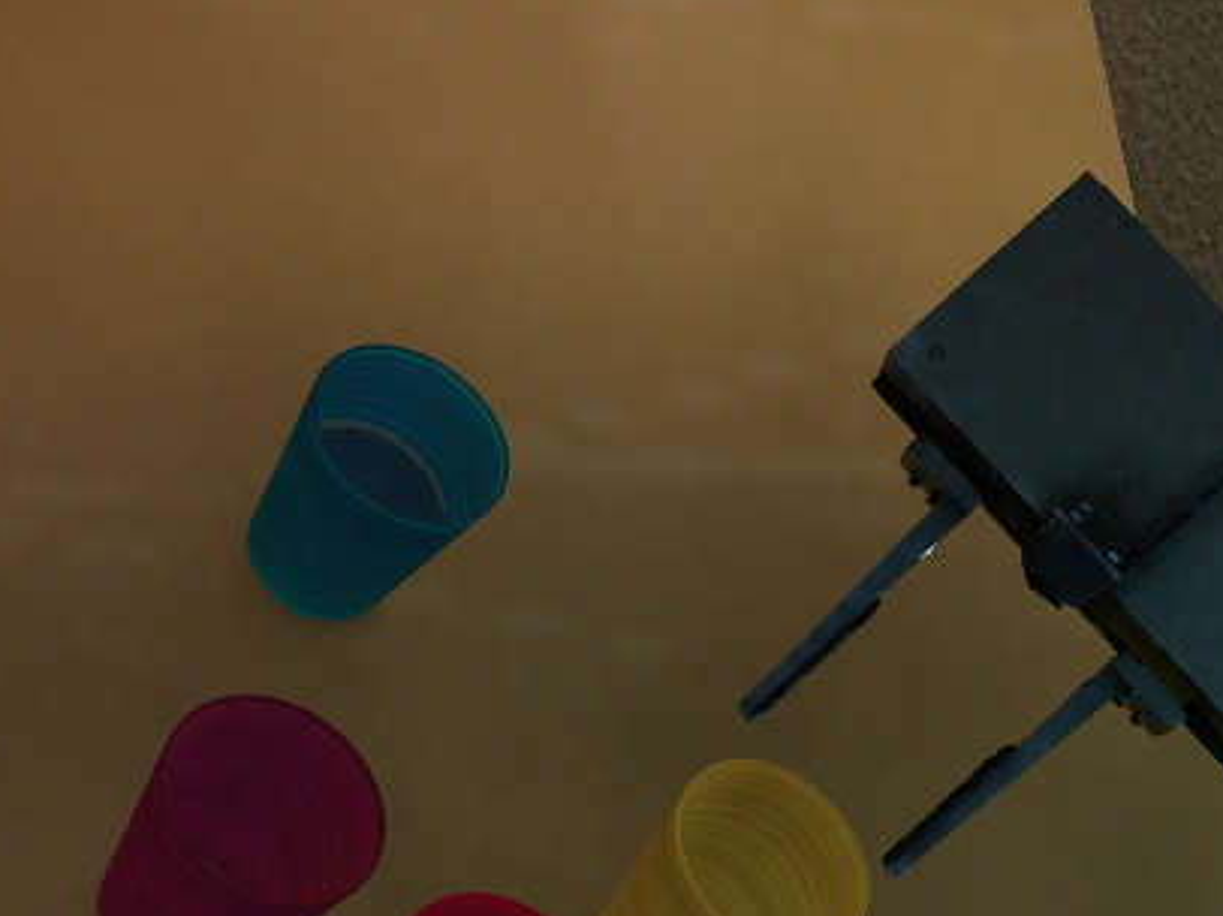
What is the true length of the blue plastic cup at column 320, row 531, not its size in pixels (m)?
0.102
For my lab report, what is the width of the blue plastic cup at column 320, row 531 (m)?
0.068
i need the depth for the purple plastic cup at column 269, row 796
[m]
1.031
